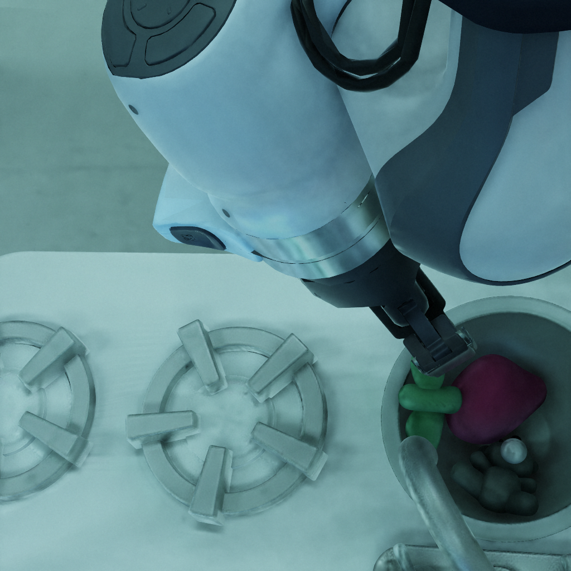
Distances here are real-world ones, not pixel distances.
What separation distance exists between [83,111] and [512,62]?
1.172m

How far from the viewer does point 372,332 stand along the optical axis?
2.817ft

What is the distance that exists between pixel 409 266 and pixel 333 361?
23.1cm

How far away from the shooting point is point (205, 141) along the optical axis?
0.495 metres

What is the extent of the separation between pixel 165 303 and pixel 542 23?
0.555 meters

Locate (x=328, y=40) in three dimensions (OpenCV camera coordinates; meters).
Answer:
(0.016, -0.090, 0.459)

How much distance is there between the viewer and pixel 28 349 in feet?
2.994

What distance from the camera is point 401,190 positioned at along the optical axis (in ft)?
1.475

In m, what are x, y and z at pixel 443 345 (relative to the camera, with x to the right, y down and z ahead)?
(0.083, 0.032, 0.654)

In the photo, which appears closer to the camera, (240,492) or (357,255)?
(357,255)

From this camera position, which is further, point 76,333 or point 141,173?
point 141,173

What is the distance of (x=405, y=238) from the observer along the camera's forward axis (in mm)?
465

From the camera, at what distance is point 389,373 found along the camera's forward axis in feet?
2.775

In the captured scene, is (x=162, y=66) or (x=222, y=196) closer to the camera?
(x=162, y=66)

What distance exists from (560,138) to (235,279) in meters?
0.493

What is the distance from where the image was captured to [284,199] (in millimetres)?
543

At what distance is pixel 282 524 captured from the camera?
827 mm
